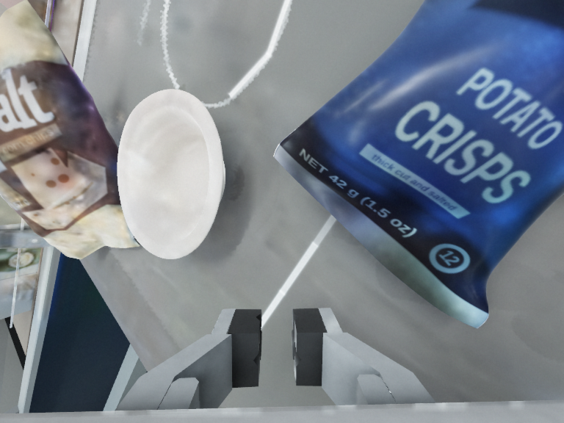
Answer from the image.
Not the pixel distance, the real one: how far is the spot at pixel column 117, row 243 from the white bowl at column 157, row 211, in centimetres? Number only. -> 12.3
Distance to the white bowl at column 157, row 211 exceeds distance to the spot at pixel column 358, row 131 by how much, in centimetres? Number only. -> 15.0
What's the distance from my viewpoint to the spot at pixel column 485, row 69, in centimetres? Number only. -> 6.7
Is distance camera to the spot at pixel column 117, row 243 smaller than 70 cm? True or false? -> True.
